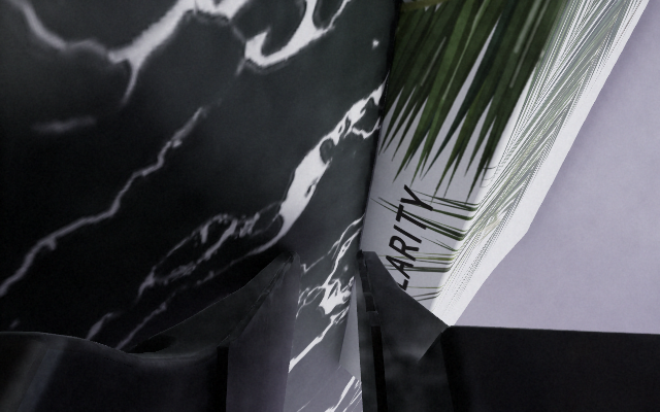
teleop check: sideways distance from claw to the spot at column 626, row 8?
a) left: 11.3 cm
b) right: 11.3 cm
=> b)
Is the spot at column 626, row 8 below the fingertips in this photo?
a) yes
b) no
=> b)
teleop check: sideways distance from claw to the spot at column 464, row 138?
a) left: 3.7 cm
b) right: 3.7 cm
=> b)
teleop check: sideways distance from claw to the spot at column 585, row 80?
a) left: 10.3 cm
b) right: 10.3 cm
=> b)
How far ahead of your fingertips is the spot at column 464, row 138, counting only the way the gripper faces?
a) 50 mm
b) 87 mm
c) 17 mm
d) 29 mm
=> c)
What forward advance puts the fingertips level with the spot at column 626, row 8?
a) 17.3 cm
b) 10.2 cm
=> b)
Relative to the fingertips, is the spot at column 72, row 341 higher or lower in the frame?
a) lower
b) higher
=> a)
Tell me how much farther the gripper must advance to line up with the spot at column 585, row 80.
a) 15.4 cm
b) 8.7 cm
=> b)
